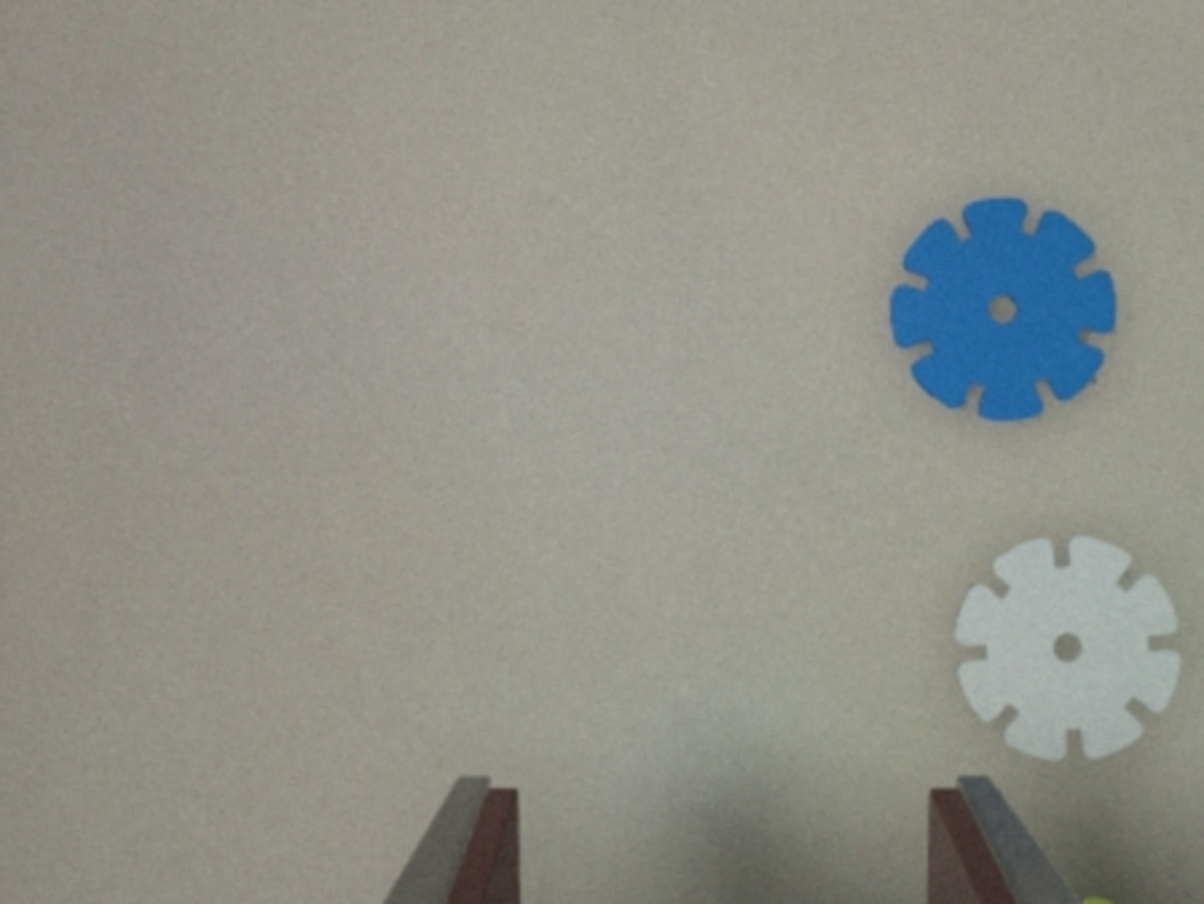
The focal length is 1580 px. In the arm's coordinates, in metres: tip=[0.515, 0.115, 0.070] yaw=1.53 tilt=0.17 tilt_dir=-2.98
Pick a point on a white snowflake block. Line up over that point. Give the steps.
White snowflake block: pixel (1143, 610)
Going straight down, the gripper lands at: (728, 774)
Offset right in the image ≈ 0.061 m
Offset up in the image ≈ 0.025 m
Image right, in the arm's axes = (cos(yaw), sin(yaw)) = (cos(1.53), sin(1.53)) = (0.041, 0.999)
Image up, in the arm's axes = (-sin(yaw), cos(yaw)) = (-0.999, 0.041)
Move = offset right · image right + offset up · image up = 0.061 · (0.041, 0.999) + 0.025 · (-0.999, 0.041) = (-0.022, 0.062) m
New position = tip + move = (0.515, 0.115) + (-0.022, 0.062) = (0.493, 0.177) m
Length of the move = √((-0.022)² + 0.062²) = 0.066 m
Lined up before the move (within 0.02 m)? 0.066 ≥ 0.02, so no
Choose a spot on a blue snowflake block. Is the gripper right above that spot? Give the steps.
Blue snowflake block: pixel (977, 342)
Going straight down, the gripper lands at: (728, 774)
Offset right in the image ≈ 0.037 m
Offset up in the image ≈ 0.065 m
Image right, in the arm's axes = (cos(yaw), sin(yaw)) = (cos(1.53), sin(1.53)) = (0.041, 0.999)
Image up, in the arm's axes = (-sin(yaw), cos(yaw)) = (-0.999, 0.041)
Move = offset right · image right + offset up · image up = 0.037 · (0.041, 0.999) + 0.065 · (-0.999, 0.041) = (-0.063, 0.040) m
New position = tip + move = (0.515, 0.115) + (-0.063, 0.040) = (0.452, 0.155) m
Length of the move = √((-0.063)² + 0.040²) = 0.075 m
Lined up (within 0.02 m)? 0.075 ≥ 0.02, so no
